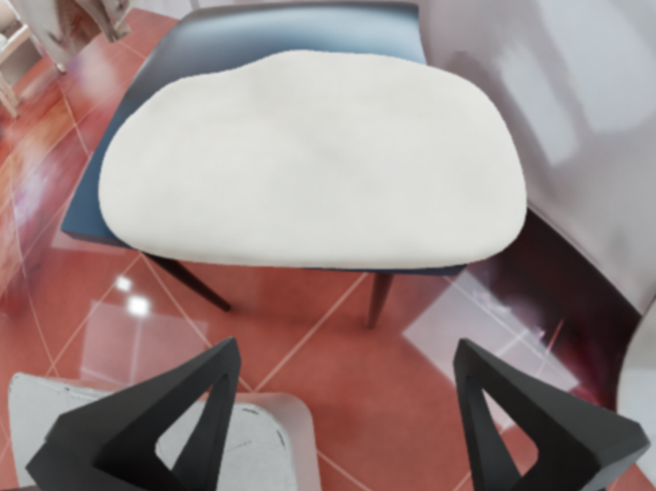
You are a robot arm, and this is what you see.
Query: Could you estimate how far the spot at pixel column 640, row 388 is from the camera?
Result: roughly 35.0 centimetres
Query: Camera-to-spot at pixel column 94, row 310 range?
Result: roughly 57.7 centimetres
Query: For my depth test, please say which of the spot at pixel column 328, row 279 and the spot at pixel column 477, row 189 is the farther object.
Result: the spot at pixel column 328, row 279
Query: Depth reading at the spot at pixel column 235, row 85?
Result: roughly 20.7 centimetres
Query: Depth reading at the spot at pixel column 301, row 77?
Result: roughly 19.7 centimetres
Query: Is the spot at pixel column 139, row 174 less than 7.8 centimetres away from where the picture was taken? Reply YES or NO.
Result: NO
